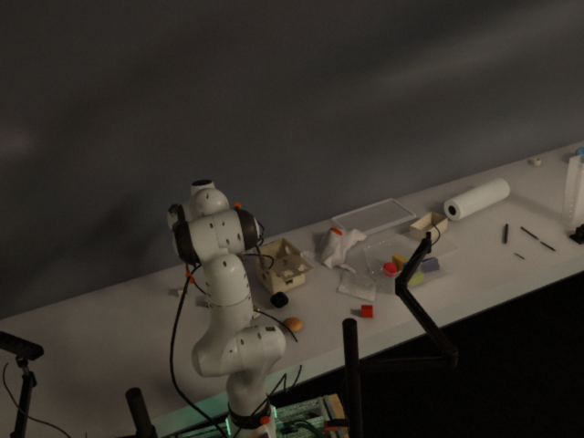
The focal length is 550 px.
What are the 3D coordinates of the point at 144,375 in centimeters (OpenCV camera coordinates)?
(-48.2, 51.2, 181.1)

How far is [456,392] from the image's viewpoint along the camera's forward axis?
294.4cm

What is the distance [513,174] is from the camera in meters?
2.74

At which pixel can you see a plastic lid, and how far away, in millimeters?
(382, 213), 2533 millimeters

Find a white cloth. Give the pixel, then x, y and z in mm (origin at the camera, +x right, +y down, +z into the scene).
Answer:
[326, 250], at (140, 129, 2271)

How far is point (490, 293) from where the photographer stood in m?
2.02

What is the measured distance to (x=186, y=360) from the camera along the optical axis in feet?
6.07

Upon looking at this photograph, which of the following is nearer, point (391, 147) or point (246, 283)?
point (246, 283)

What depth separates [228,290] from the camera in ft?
4.40

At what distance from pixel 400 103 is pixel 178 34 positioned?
3.308 feet

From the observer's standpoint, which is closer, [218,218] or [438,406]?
[218,218]

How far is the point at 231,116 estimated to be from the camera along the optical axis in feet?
7.03

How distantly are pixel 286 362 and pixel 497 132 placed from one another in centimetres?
164.8

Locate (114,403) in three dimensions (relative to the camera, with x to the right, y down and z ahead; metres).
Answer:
(-0.551, 0.574, 1.720)

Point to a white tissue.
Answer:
(359, 282)

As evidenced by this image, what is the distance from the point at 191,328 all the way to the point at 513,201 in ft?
5.08

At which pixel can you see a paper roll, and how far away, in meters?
(488, 194), 2.445 meters

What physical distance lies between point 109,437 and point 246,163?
113.1 cm

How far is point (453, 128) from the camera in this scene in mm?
2604

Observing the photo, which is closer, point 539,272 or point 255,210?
point 539,272

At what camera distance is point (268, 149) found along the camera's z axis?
89.37 inches
